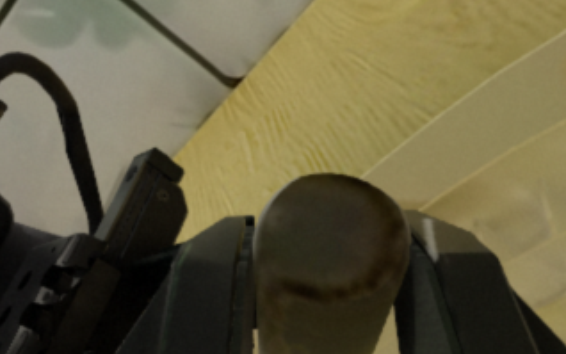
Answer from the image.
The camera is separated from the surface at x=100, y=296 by 170 millimeters.
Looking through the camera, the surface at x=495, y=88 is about 281 millimeters away.
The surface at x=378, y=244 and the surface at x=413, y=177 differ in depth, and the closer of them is the surface at x=378, y=244.
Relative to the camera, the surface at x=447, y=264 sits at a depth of 78 millimeters.
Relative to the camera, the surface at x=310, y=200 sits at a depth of 91 millimeters.
